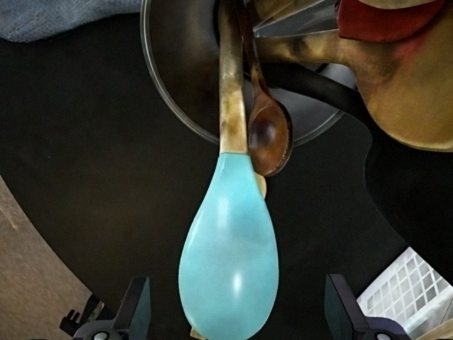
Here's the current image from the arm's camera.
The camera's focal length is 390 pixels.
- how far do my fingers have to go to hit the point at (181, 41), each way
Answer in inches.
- The move is 2 inches to the left, 5 inches up and 6 inches forward.
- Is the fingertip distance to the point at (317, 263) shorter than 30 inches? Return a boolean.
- True
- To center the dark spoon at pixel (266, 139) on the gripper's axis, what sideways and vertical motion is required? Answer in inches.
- In the gripper's own frame, pointing the fingers straight at the dark spoon at pixel (266, 139) calls for a shift of 1 inch to the right and 2 inches up.
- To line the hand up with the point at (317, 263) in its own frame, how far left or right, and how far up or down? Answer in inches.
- To center the point at (317, 263) on the tool axis, the gripper moves 4 inches to the right and 5 inches down.
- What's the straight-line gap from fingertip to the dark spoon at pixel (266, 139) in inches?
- The gap is 4 inches.
